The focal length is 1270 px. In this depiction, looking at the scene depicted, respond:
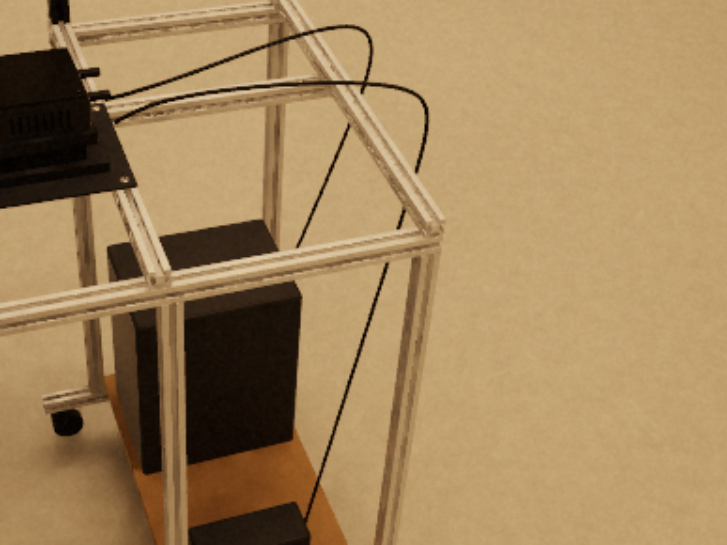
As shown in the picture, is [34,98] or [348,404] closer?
[34,98]

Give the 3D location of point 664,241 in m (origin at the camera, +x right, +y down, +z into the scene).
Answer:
(0.532, -0.055, 2.243)

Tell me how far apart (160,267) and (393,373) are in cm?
89.9

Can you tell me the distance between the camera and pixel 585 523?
1.746 meters

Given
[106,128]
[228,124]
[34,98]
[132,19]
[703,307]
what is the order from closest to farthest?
[34,98]
[106,128]
[132,19]
[703,307]
[228,124]

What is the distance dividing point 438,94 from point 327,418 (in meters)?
0.923

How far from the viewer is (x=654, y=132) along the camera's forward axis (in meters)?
2.510

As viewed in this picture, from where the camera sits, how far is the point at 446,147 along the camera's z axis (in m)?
2.414

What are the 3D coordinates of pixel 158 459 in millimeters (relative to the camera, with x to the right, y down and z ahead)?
(-262, 239, 1626)

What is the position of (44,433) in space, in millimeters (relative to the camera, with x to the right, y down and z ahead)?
(-451, 227, 1794)

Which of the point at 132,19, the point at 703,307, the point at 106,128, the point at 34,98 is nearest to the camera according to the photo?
the point at 34,98

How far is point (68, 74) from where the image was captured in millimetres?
1139

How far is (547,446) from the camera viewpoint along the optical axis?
1849mm

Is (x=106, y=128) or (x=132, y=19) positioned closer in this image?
(x=106, y=128)

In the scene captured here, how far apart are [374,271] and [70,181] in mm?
1013

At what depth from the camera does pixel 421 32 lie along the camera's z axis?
274.0 centimetres

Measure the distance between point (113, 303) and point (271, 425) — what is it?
2.040 ft

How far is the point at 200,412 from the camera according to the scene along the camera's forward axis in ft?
5.243

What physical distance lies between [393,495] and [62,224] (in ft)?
3.217

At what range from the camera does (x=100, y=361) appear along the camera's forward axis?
5.653ft

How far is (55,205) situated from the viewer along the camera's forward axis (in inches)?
86.09

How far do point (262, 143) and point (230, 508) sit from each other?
937 millimetres

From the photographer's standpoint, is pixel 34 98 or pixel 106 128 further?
pixel 106 128
